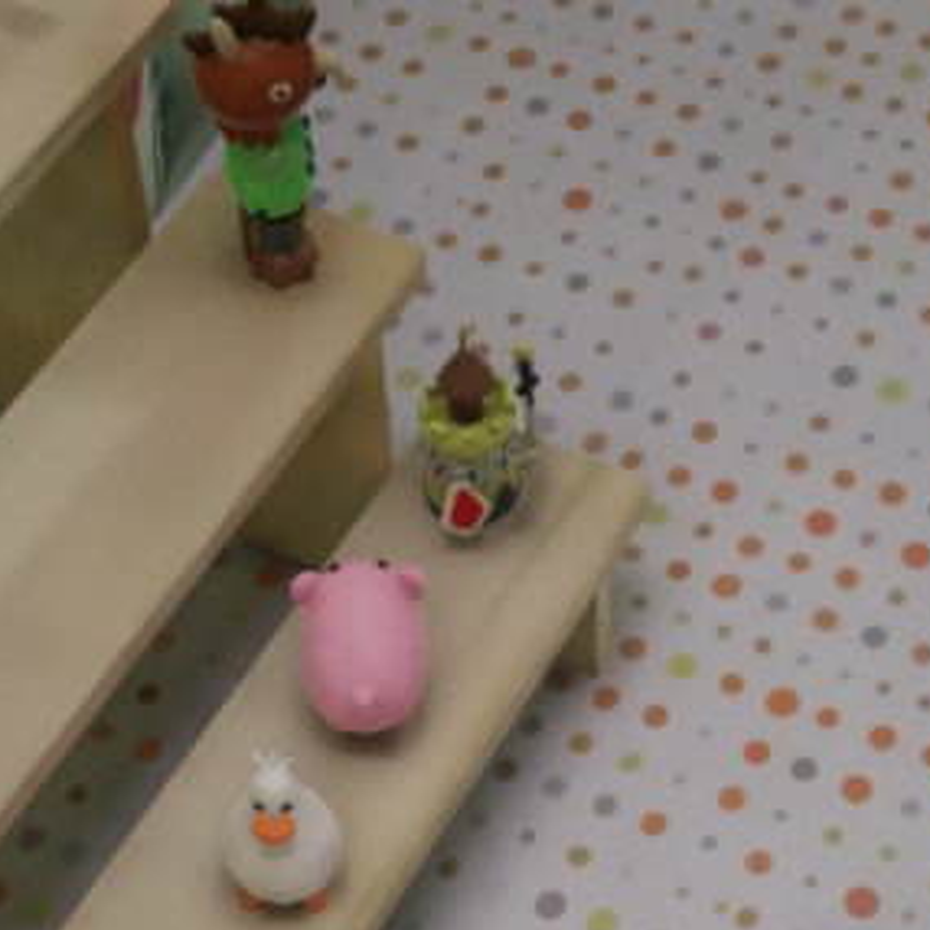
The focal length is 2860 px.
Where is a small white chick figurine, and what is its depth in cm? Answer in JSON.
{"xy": [285, 840], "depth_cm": 67.6}
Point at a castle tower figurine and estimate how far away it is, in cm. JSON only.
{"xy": [478, 429], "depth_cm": 74.6}
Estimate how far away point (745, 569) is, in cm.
83.4
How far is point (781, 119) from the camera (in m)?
0.947
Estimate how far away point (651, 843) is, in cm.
77.7
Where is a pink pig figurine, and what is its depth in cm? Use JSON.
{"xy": [363, 621], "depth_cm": 71.0}
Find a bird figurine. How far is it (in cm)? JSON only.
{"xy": [275, 148], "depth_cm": 70.3}
